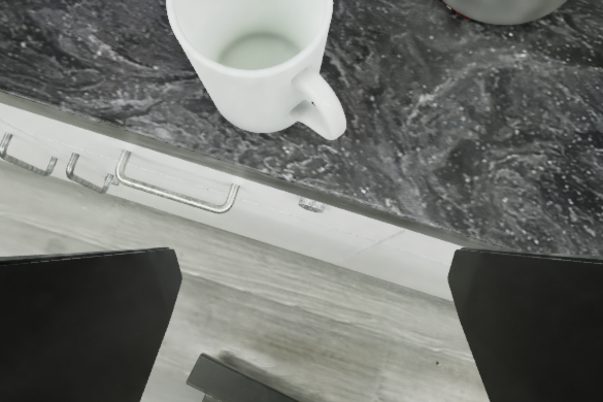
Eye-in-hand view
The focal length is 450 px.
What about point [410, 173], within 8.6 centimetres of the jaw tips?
no
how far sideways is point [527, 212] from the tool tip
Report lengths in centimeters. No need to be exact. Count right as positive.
13
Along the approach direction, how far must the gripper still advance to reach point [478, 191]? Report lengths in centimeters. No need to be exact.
14
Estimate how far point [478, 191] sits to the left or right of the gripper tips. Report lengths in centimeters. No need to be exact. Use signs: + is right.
10
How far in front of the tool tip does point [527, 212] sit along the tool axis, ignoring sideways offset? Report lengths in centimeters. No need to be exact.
13
